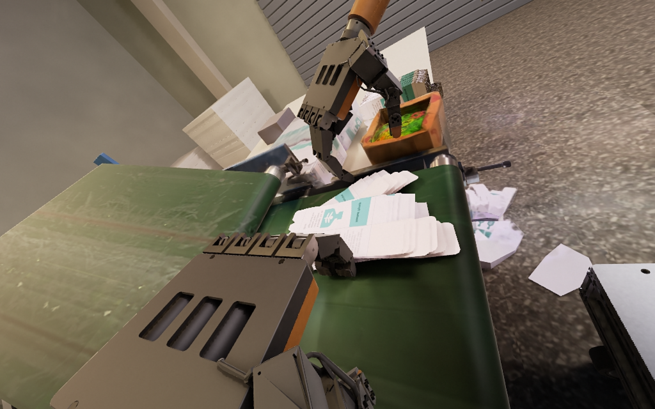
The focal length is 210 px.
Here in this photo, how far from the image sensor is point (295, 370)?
96mm

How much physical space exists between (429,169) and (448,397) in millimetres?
297

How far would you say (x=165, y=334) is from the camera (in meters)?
0.143

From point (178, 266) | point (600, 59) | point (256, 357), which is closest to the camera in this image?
point (256, 357)

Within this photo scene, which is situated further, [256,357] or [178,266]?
[178,266]

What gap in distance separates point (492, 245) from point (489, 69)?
1639mm

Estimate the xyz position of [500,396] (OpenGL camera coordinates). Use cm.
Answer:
(14.1, -15.6, -17.5)

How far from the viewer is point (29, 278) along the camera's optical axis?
1.287ft

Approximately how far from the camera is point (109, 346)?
5.78 inches

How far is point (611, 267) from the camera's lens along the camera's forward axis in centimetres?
40.1

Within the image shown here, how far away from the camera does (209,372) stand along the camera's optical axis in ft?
0.378

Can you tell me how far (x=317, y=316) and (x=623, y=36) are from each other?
2.257m

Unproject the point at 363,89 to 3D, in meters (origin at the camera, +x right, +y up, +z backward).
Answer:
(0.056, 0.177, -0.330)

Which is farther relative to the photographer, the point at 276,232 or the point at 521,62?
the point at 521,62

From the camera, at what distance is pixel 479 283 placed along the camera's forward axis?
233mm

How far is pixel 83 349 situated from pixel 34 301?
0.552 ft

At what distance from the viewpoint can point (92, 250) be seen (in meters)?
0.413

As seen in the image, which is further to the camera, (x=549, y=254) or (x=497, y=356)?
(x=549, y=254)

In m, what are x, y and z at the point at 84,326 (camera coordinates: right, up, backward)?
(-0.357, -0.180, -0.316)

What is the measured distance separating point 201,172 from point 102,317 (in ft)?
1.081

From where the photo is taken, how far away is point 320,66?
41.8cm

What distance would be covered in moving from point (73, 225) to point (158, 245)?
0.838ft

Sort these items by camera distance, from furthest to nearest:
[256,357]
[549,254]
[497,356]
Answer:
[549,254] > [497,356] > [256,357]
